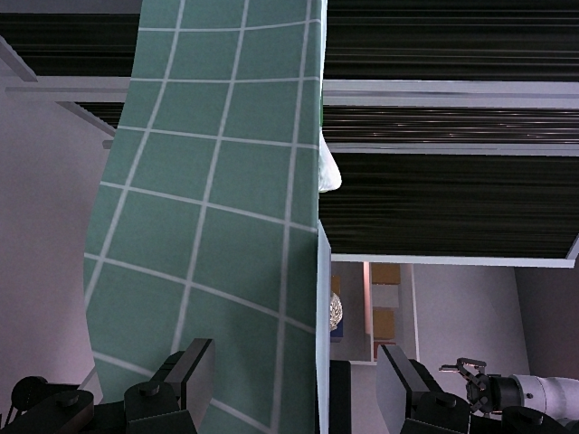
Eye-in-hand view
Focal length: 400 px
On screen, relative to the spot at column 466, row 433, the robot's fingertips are higher.
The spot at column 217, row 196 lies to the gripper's left.
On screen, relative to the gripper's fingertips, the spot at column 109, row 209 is higher.
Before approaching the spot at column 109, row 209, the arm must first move 8.9 cm left and 5.6 cm up.
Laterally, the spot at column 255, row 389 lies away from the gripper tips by 1.6 cm left.
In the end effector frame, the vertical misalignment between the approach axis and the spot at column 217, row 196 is 6.2 cm up.
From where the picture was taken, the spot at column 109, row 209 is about 19.3 cm away.
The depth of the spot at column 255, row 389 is 16.5 cm.
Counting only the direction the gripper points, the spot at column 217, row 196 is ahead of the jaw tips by 5.7 cm.
